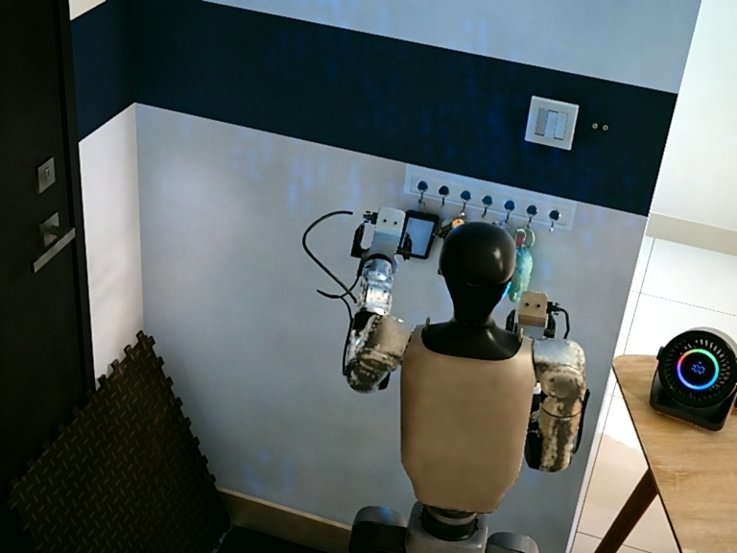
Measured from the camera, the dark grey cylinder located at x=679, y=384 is 7.2 ft away.
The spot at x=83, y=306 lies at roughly 8.0 ft from the camera.
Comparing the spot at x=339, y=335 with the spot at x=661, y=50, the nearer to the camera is the spot at x=661, y=50.
